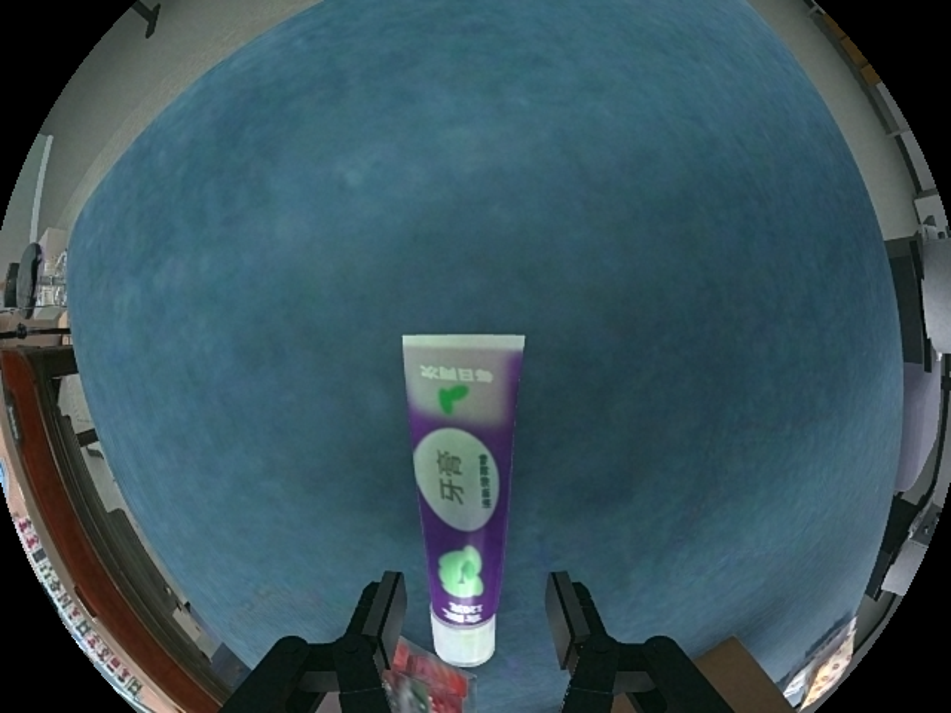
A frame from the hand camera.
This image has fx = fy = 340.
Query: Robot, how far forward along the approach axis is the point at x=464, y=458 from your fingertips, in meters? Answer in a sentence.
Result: Counting only the direction the gripper points, the point at x=464, y=458 is ahead of the jaw tips by 0.02 meters.
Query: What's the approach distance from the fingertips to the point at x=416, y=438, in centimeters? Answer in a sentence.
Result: Counting only the direction the gripper points, the point at x=416, y=438 is ahead of the jaw tips by 3 centimeters.
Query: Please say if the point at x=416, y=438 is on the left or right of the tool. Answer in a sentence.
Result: With the gripper as reference, the point at x=416, y=438 sits to the left.
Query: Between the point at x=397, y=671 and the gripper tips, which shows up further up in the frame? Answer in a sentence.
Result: The gripper tips are further up in the frame.
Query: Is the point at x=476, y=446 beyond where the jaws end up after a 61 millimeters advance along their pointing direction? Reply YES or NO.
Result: NO
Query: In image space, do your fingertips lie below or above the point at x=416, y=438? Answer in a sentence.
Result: The fingertips appear below the point at x=416, y=438 in the image.
